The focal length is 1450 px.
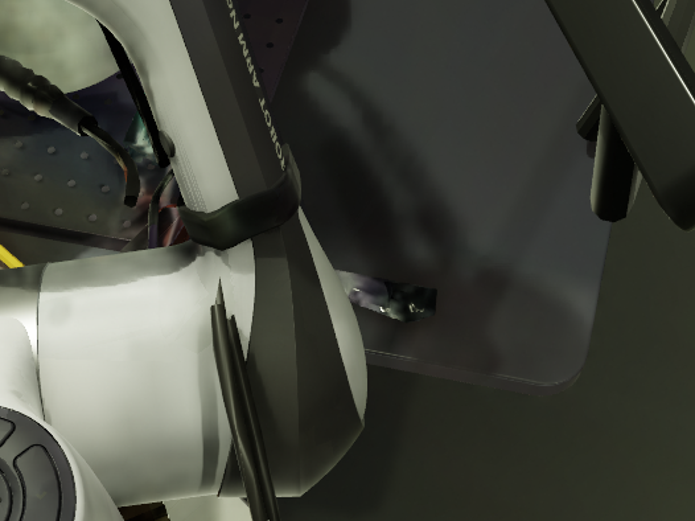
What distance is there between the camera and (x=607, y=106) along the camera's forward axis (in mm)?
568

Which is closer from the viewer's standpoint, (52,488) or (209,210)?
(52,488)

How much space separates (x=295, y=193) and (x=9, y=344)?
0.112 m

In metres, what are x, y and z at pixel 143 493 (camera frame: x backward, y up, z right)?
(-0.531, -0.085, -0.075)

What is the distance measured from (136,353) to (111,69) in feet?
1.837

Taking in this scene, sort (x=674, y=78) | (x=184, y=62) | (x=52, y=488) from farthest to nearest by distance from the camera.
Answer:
(x=674, y=78) > (x=184, y=62) > (x=52, y=488)

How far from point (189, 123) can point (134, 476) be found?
0.131m

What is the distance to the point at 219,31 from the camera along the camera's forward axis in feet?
1.572

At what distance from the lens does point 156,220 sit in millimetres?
930

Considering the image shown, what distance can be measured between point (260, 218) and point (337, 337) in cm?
5.7

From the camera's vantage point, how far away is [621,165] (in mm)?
649

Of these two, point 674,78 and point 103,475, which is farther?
point 674,78

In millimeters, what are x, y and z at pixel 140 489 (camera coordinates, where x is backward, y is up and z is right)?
(-528, -83, -75)

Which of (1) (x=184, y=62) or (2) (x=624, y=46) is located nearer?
(1) (x=184, y=62)

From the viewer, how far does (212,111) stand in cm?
48.5

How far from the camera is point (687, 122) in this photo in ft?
1.795

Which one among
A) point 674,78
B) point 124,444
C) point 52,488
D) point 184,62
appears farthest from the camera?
point 674,78

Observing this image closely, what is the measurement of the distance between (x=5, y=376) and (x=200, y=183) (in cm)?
9.2

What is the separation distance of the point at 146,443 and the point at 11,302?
2.82 inches

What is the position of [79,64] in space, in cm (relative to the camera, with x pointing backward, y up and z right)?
(-101.9, 13.9, -19.0)

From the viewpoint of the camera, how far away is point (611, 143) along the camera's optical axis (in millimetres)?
639

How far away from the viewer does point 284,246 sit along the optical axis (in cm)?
50.5

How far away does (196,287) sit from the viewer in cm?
51.5
